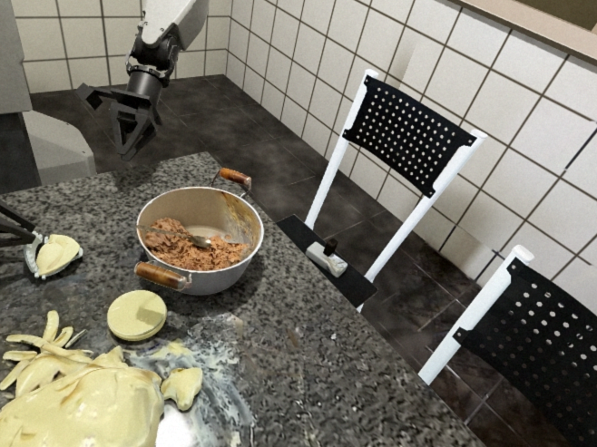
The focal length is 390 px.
> Work out whether the chair at pixel (358, 289) or point (298, 377) is the more distant one. Use a full sentence.
Comparing point (298, 377) and the chair at pixel (358, 289), the more distant object is the chair at pixel (358, 289).
> How much more distant than the small yellow dough scrap at pixel (181, 383) is point (2, 63)? Use a full sentence.
Subtracting the depth of the small yellow dough scrap at pixel (181, 383) from that of point (2, 63) gives 370 mm.
> Estimate depth: the yellow dough round at pixel (130, 316). Use a full sentence.
The yellow dough round at pixel (130, 316) sits 546 mm from the camera.
> Compute the norm of the vector from the small yellow dough scrap at pixel (181, 383) to the chair at pixel (358, 289). Use a full sentence.
Taking depth into account, the small yellow dough scrap at pixel (181, 383) and the chair at pixel (358, 289) are 685 mm apart.
> Work out whether point (179, 146) or the metal pot at pixel (232, 221) is the more distant one. Use a full sentence.
Between point (179, 146) and the metal pot at pixel (232, 221), the more distant from the lens is point (179, 146).
> Tell me: point (254, 145) or point (509, 198), which is nearer the camera? Use a full sentence.
Between point (509, 198) and point (254, 145), the nearer to the camera turns out to be point (509, 198).
